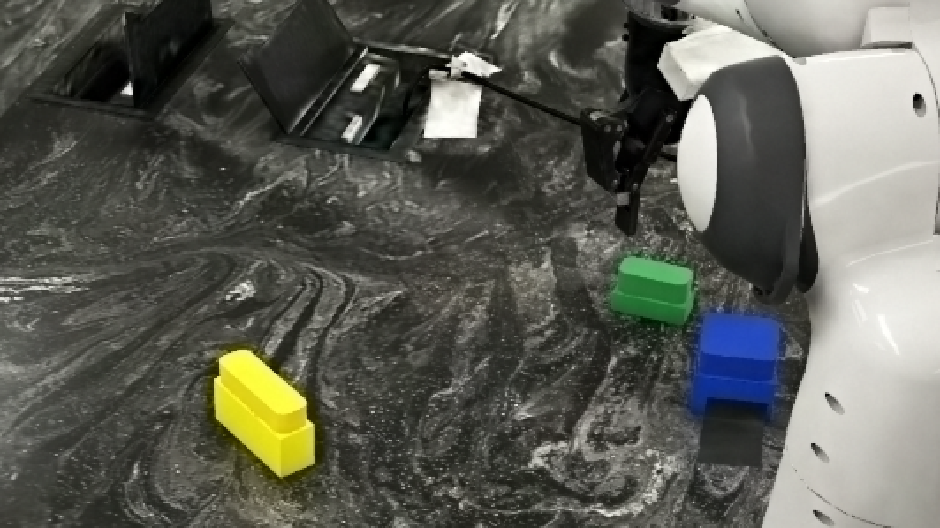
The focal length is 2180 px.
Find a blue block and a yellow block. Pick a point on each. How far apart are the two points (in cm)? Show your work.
Blue block: at (746, 362), depth ≈ 169.0 cm
Yellow block: at (290, 435), depth ≈ 165.3 cm
Offset in the image plane ≈ 35.8 cm
Depth offset = 169.0 - 165.3 = 3.7 cm
Distance = √(offset in the image plane² + depth offset²) = √(35.8² + 3.7²) = 36.0 cm
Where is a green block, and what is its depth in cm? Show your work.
Location: (644, 285)
Edges: (618, 281), (694, 299)
Size in the image = √((694 - 618)² + (299 - 281)²) = 78 px
Actual size ≈ 6.5 cm
Depth = focal length · actual size / size in the image = 2180 · 6.5 / 78 = 181.7 cm
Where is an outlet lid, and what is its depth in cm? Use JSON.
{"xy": [304, 50], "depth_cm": 216.3}
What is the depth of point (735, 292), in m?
1.868
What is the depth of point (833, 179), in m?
1.022
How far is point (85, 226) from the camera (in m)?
1.969
